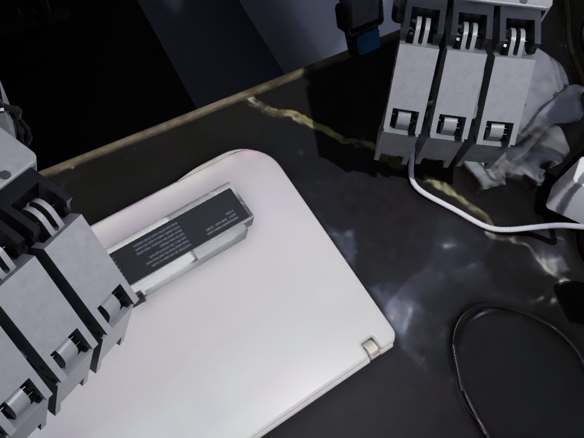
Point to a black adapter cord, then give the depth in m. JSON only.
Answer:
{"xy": [461, 388], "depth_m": 0.539}

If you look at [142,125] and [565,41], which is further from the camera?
[142,125]

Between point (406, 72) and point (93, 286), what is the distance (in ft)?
0.812

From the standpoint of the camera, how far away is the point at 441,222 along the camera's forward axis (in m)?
0.591

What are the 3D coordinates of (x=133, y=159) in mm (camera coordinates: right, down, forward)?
(-134, -50, 562)

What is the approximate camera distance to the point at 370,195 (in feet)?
1.930

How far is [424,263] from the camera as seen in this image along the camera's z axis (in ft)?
1.886

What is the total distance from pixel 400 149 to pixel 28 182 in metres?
0.281

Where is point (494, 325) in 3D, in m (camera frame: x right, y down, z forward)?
(0.173, 0.091, 0.566)

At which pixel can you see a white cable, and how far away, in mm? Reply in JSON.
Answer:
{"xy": [554, 224], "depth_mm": 551}

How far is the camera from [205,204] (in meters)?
0.505

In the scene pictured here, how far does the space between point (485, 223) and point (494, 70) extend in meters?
0.187

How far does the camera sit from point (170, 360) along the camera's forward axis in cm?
47.8

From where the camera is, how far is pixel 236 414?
47.2cm

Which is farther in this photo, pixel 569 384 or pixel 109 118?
pixel 109 118

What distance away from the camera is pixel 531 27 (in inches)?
17.17

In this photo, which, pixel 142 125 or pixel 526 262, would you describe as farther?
pixel 142 125

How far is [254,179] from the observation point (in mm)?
540

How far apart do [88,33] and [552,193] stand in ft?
2.994
